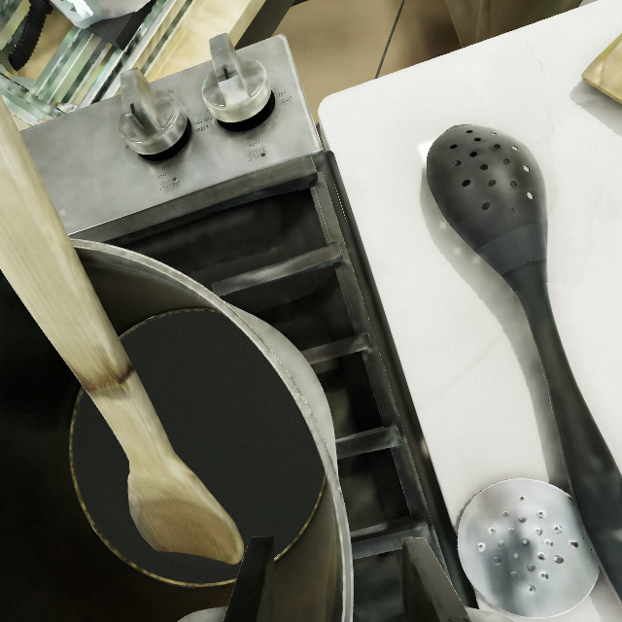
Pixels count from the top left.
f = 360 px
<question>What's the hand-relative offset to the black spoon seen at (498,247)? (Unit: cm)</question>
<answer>The fingertips need to go 10.7cm to the right, 12.6cm up and 10.2cm forward.</answer>
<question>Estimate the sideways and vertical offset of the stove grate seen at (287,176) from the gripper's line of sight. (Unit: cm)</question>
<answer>2.3cm to the left and 17.6cm up in the gripper frame.</answer>
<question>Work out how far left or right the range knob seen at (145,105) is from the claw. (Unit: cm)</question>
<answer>My estimate is 12.4cm to the left.</answer>
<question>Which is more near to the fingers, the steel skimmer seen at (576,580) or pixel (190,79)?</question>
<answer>The closer one is the steel skimmer seen at (576,580).</answer>
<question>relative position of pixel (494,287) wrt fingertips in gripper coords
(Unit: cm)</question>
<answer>It needs 11.9cm to the right, 10.5cm up and 13.1cm forward.</answer>
